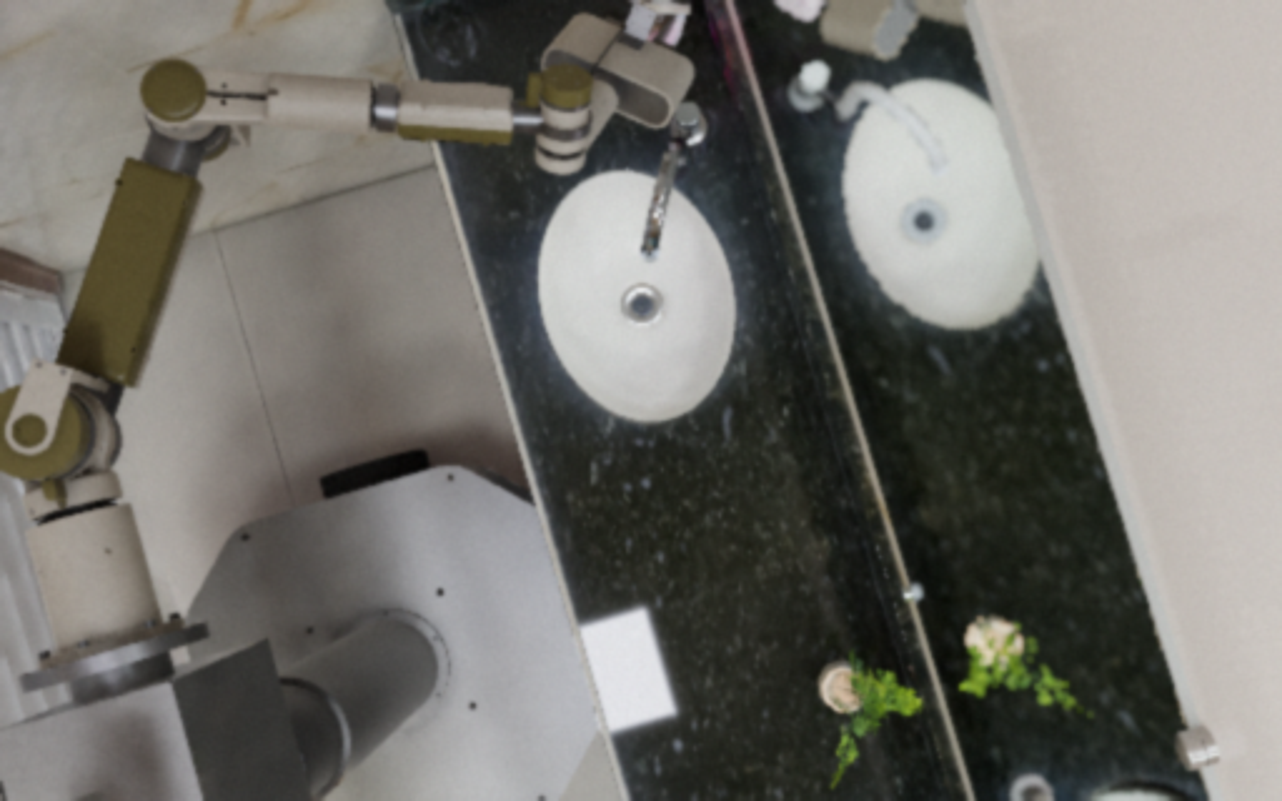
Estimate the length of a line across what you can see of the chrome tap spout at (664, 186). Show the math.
Physical size: about 14.8 cm
Edges: (645, 262), (678, 137)
Size in the image = sqrt((678 - 645)^2 + (262 - 137)^2) = 129 px
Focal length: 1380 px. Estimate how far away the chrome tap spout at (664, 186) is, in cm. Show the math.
Distance from the camera = focal length * physical size / size in the image = 1380 * 14.8 / 129 = 158.3 cm
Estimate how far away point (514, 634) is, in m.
2.196
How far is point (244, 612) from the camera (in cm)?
221.3
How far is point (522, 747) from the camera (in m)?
2.189
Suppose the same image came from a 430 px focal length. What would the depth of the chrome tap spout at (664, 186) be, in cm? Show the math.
Distance from the camera = focal length * physical size / size in the image = 430 * 14.8 / 129 = 49.3 cm
